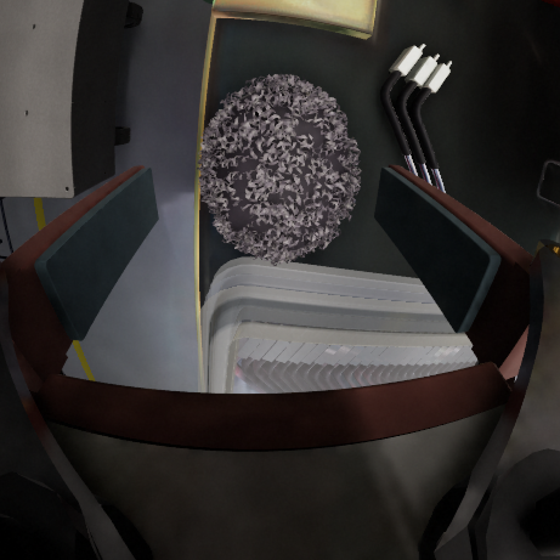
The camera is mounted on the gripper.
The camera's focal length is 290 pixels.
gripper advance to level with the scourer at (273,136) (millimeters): 13
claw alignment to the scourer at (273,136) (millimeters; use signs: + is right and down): +3, -14
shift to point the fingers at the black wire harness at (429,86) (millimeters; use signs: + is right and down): +85, -42
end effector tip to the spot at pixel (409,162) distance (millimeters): 88
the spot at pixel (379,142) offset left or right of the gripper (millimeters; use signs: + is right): +62
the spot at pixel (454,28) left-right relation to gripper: right
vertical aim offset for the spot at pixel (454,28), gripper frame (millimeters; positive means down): -84
